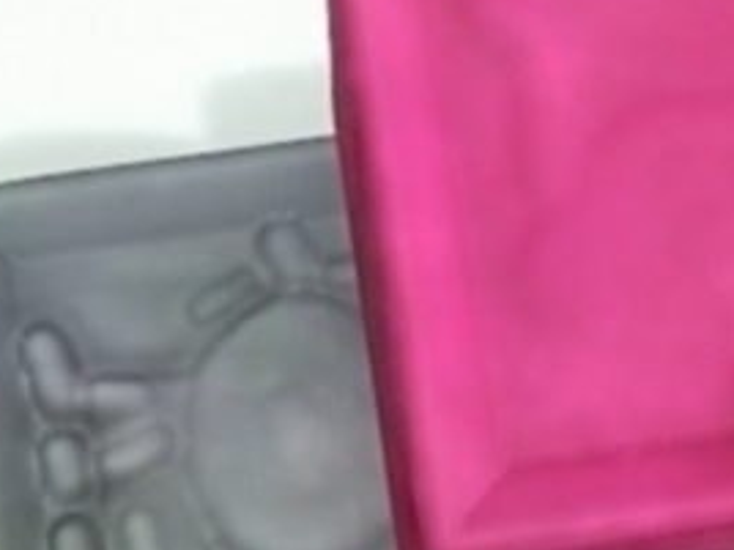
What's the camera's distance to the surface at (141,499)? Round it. 28 cm
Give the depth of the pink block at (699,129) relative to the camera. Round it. 23 cm
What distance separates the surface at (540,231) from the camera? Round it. 23 cm
